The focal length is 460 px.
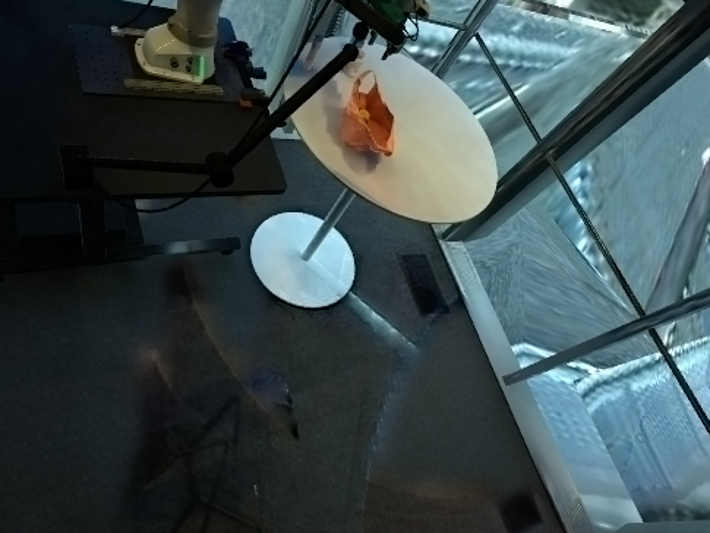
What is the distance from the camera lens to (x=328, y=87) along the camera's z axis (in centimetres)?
165.7

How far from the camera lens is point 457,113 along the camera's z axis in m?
1.95

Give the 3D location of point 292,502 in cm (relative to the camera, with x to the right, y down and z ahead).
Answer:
(-26.4, 100.1, 192.5)

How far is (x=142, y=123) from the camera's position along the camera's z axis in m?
1.26

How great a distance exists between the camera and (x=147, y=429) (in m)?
1.83

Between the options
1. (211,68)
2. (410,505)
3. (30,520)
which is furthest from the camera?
(410,505)

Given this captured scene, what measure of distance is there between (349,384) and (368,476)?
0.43 meters

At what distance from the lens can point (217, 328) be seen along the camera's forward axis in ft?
7.06

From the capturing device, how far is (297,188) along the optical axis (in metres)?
2.78

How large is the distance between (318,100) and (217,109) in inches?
14.36

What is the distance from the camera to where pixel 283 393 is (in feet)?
7.01

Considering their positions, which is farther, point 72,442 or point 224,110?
point 72,442

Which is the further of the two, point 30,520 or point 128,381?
point 128,381

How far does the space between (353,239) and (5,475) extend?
6.279ft

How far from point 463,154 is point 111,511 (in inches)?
74.21

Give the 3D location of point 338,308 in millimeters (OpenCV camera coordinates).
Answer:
(-84, 227, 2491)

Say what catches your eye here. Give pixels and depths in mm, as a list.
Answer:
- salmon-pink plastic bag (375, 136): 1625 mm

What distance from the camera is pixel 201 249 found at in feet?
7.17
